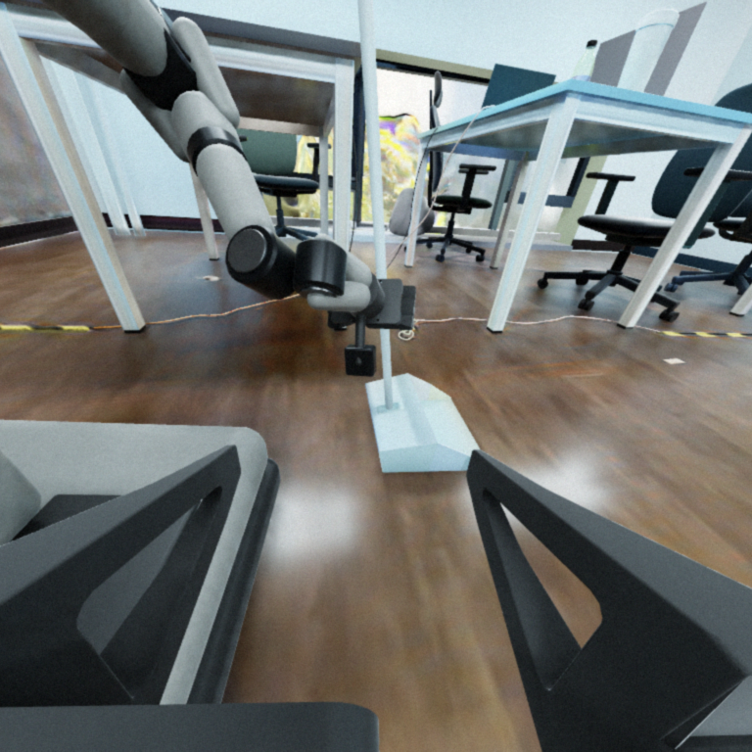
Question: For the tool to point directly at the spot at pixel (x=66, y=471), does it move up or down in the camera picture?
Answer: Move down in the image.

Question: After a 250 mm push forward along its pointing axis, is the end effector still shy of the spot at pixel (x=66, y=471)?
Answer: No.

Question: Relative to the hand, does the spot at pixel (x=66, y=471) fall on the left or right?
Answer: Pretty sure it's left.

